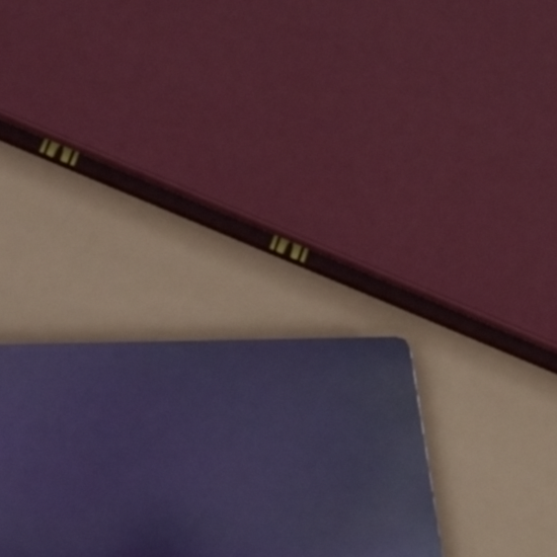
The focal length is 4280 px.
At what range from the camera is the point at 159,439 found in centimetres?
92.8

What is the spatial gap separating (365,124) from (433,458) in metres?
0.081

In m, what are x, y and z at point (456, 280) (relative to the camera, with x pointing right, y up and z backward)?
(0.040, -0.001, -0.968)

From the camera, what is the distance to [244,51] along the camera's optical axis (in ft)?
3.226

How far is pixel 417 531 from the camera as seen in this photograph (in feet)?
3.062

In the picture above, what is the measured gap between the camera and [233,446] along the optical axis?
3.055ft

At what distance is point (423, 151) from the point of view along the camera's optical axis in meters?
0.983

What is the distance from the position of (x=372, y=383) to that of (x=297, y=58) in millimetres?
86

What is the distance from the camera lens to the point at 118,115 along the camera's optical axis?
0.965 metres

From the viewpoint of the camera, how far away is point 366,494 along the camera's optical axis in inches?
36.78

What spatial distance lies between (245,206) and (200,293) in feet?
0.073

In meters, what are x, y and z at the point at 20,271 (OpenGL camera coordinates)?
(-0.057, 0.002, -0.951)

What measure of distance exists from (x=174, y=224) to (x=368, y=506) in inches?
3.22

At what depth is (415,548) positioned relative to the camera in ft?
3.056
